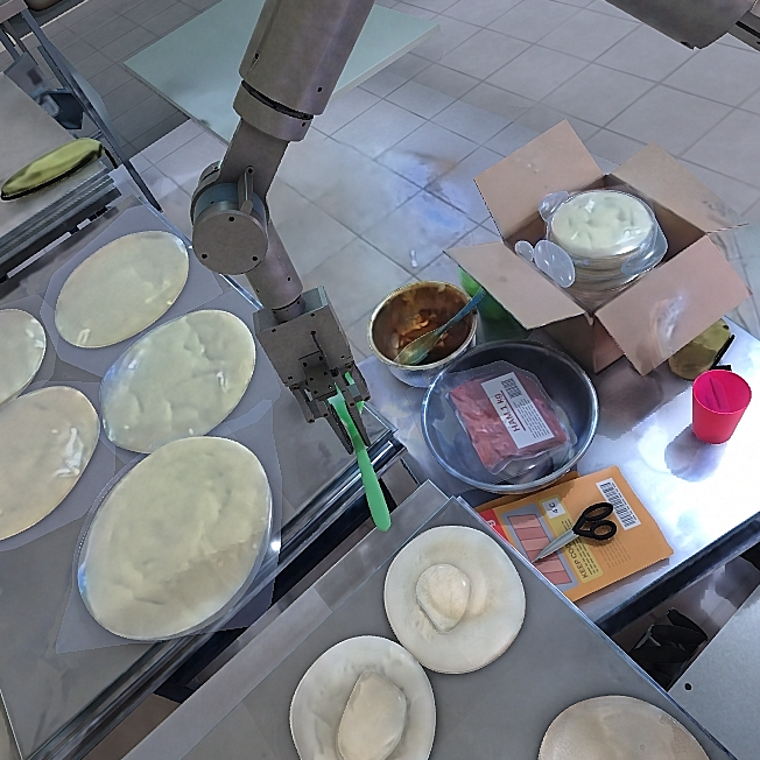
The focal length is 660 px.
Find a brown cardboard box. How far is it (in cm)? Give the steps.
Position in the image: (688, 211)
Edges: (502, 159), (702, 332)
Apparent size = √((702 - 502)² + (332 - 159)²) = 264 px
True size ≈ 44.1 cm
Depth = focal length · true size / apparent size = 660 · 44.1 / 264 = 110.2 cm
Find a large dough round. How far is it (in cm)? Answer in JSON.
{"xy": [154, 403], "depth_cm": 108.5}
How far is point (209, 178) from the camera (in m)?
0.551
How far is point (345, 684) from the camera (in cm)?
69.2
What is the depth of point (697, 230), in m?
1.022
